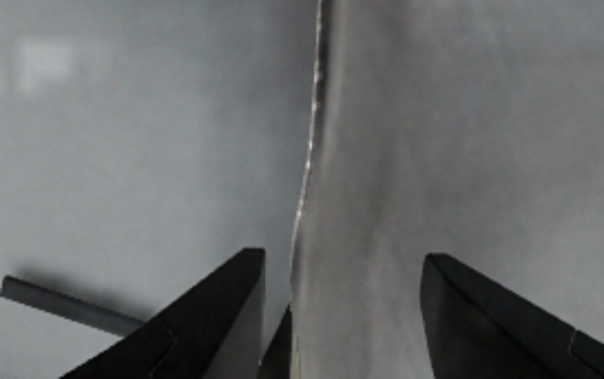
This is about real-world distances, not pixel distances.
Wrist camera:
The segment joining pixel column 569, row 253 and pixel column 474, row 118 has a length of 3.8 centimetres.
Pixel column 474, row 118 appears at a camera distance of 10.9 centimetres.
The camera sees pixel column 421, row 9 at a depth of 9.9 centimetres.
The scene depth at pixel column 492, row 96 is 10.7 centimetres.
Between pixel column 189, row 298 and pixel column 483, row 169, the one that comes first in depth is pixel column 189, row 298.
